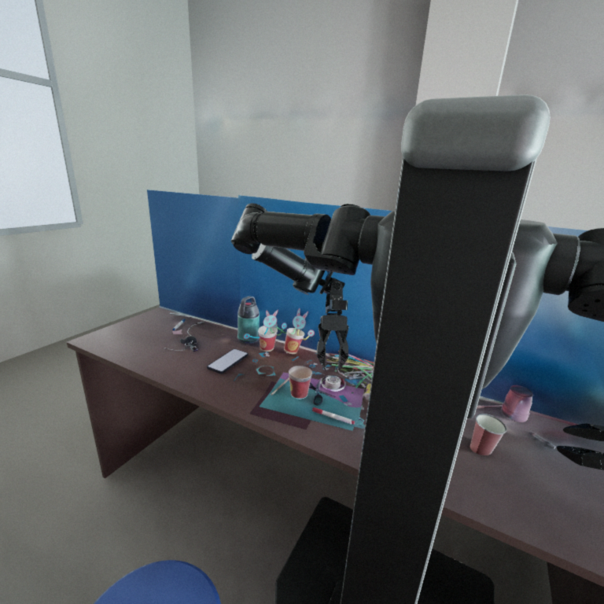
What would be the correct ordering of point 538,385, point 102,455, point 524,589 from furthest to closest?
point 102,455 → point 524,589 → point 538,385

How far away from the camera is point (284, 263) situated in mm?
1007

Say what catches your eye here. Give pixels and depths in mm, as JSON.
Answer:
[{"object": "cup", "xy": [292, 337], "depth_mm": 1321}, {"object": "teal paper sheet", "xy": [279, 410], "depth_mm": 1036}, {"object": "pinkish red container", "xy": [521, 402], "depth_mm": 1015}, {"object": "phone", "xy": [226, 361], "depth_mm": 1268}]

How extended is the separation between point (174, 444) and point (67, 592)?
71.5 cm

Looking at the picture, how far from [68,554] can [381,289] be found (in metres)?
1.59

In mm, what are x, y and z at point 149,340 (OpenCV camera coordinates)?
(-635, 159, 1417)

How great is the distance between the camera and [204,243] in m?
1.49

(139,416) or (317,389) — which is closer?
(317,389)

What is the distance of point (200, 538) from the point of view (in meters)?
1.39

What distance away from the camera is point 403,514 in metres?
0.61

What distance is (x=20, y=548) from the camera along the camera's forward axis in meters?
1.33

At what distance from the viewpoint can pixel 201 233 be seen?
4.858 ft

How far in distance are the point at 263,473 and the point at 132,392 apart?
2.521 ft

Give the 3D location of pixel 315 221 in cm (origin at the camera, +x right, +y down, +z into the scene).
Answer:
(3.0, -17.8, 74.8)

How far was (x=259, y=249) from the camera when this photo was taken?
98.7 centimetres

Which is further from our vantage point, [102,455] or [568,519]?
[102,455]

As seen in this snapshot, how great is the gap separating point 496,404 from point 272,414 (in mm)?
732

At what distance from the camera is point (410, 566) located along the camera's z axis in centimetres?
63.5
